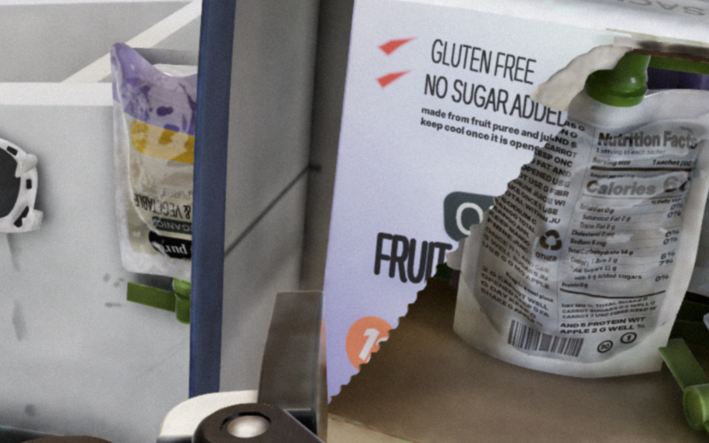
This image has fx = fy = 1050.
Need the farther of the surface at <283, 240> and the sachet located at <704, 400> from the camera. Answer in a sentence.
Checking the surface at <283, 240> against the sachet located at <704, 400>, the farther from the camera turns out to be the surface at <283, 240>.
Which is the more distant of the surface at <651, 45> and the surface at <298, 255>? Answer in a sentence.
Of the two, the surface at <651, 45> and the surface at <298, 255>, the farther is the surface at <298, 255>.
camera to the surface at <546, 325> distance pls
I need it in m. Answer in a sentence.
The camera's distance to the surface at <546, 325> comes out to 0.357 m.
